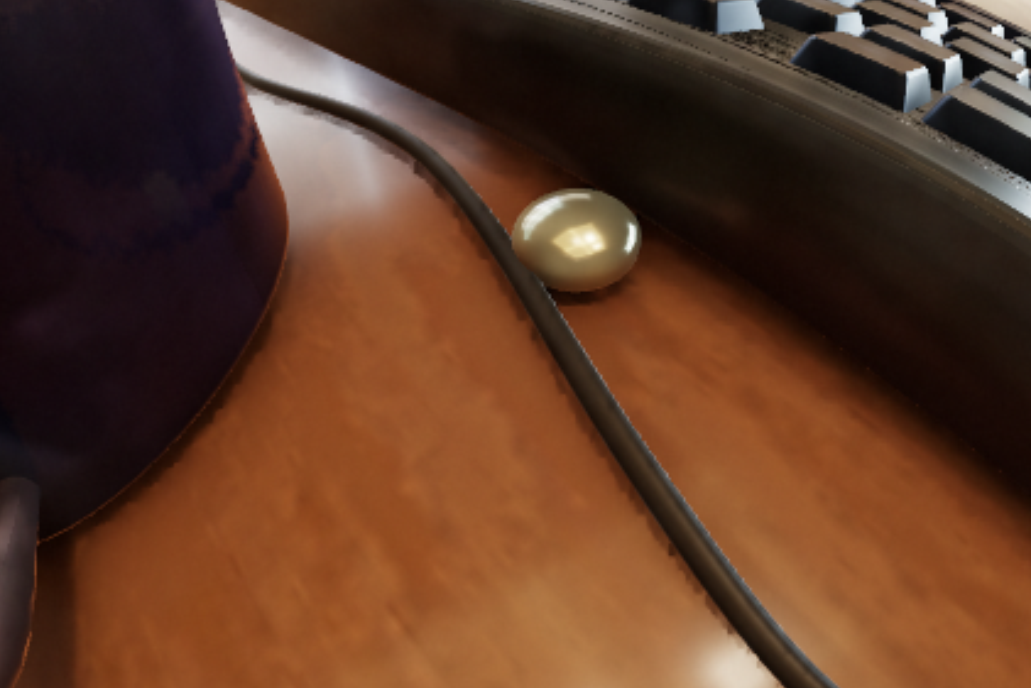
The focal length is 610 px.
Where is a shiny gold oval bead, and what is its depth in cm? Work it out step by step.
Position in the image: (596, 258)
Edges: (512, 239), (641, 239)
Span in the image = 641 - 512 = 129 px
Physical span ≈ 1.6 cm
Depth = focal length * physical span / span in the image = 610 * 1.6 / 129 = 7.6 cm
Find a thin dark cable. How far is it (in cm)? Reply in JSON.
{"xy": [706, 557], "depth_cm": 5.4}
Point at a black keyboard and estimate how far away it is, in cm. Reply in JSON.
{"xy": [547, 20], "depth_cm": 7.6}
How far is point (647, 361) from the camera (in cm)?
7.3
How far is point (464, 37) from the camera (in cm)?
9.1
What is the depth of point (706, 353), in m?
0.073
